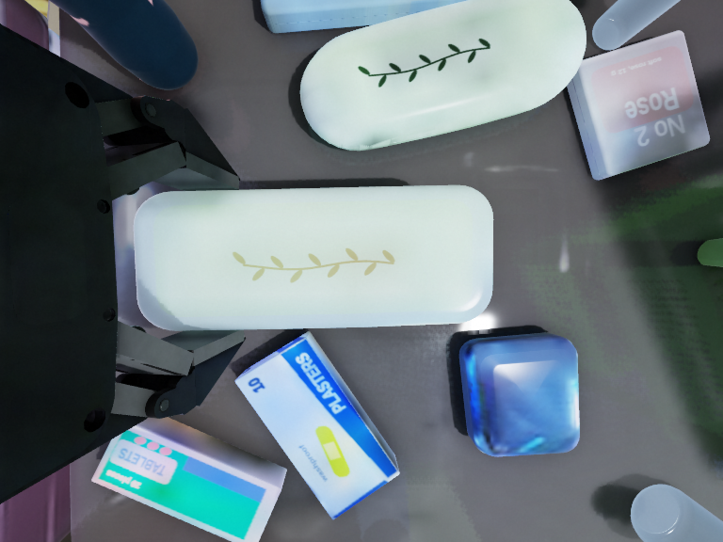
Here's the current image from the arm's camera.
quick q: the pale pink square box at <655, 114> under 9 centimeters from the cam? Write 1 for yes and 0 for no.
0
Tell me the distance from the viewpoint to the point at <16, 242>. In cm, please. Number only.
5.3
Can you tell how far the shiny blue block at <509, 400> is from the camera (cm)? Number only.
17.5
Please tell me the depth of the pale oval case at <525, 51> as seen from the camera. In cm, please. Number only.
16.2
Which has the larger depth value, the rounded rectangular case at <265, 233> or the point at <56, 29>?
point at <56, 29>
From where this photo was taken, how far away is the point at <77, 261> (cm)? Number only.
6.3
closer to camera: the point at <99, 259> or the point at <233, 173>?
point at <99, 259>
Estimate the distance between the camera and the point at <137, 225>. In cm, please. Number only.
13.3
